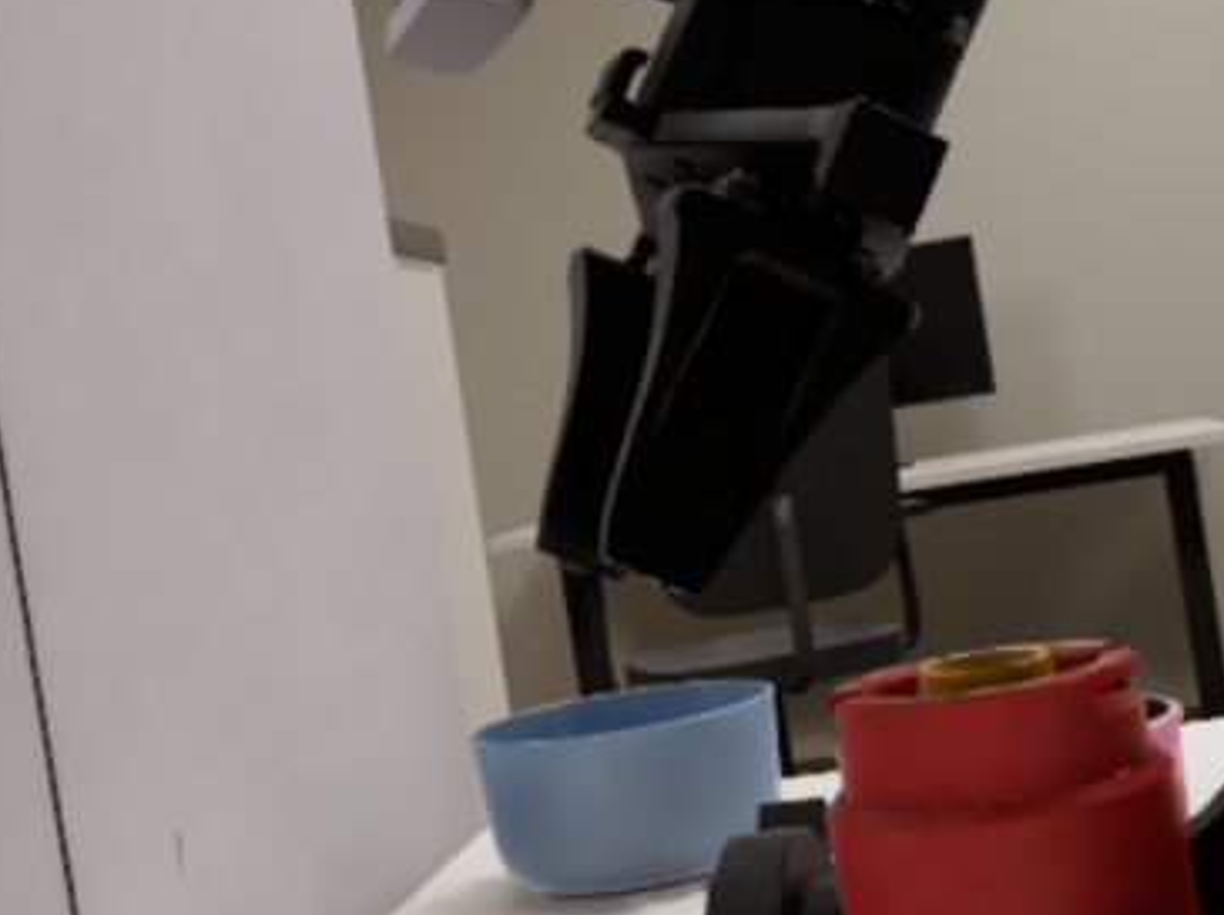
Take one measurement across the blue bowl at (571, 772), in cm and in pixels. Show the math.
Real size ≈ 10.4 cm
Opposite edges: (486, 816), (777, 767)
Size in pixels = √((777 − 486)² + (816 − 767)²) = 295 px
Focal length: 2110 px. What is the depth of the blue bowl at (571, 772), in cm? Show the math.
Depth = focal length × real size / size in pixels = 2110 × 10.4 / 295 = 74.4 cm
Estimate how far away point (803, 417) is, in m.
0.417
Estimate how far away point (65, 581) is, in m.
0.564
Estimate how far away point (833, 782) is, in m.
0.881
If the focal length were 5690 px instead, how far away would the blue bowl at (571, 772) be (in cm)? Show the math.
Depth = focal length × real size / size in pixels = 5690 × 10.4 / 295 = 200.6 cm
